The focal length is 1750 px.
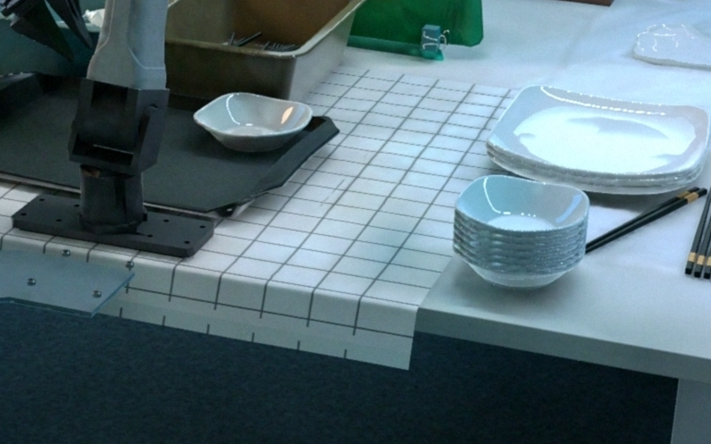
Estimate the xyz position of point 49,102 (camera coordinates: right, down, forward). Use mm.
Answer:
(-368, -144, 2112)

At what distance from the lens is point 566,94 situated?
6.912 feet

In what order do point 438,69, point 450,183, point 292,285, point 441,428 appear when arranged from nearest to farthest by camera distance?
1. point 292,285
2. point 450,183
3. point 438,69
4. point 441,428

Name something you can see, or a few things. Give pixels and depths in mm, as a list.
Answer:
- dish (483, 205): 1735 mm
- translucent flat slab (660, 44): 2374 mm
- plate (673, 149): 1989 mm

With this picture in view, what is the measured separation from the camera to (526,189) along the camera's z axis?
5.748ft

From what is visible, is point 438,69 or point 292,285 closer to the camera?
point 292,285

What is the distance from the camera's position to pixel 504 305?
1.67 metres

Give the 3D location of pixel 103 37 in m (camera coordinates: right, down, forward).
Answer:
(-0.248, -0.181, 1.727)

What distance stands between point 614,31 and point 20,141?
898 millimetres

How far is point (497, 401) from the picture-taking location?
299.5 centimetres

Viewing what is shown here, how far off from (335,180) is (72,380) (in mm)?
1221

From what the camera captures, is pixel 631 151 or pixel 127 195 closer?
pixel 127 195

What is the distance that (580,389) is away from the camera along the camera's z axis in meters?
3.04

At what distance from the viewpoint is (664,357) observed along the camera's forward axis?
1.60 metres

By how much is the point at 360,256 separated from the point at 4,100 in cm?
55.0

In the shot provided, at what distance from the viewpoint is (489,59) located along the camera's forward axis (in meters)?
2.33

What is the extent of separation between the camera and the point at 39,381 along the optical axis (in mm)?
3005

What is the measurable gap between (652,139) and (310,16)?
1.737ft
